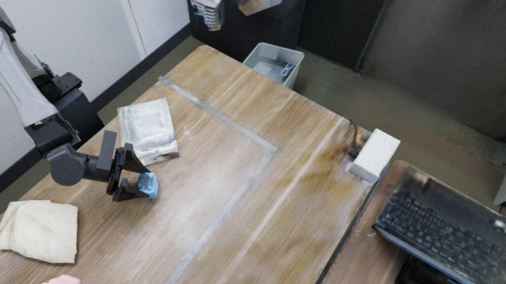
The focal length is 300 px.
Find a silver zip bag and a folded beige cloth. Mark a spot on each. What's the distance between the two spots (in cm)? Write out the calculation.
Silver zip bag: at (138, 120), depth ≈ 89.3 cm
Folded beige cloth: at (52, 225), depth ≈ 73.2 cm
Gap across the image ≈ 32.2 cm
Depth gap = 89.3 − 73.2 = 16.1 cm
Distance = √(gap across the image² + depth gap²) = √(32.2² + 16.1²) = 36.0 cm
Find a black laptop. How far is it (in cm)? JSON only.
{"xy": [472, 248], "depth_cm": 73.5}
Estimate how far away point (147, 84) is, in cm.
215.7
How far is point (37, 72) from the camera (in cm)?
81.8
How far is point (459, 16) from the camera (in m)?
1.604
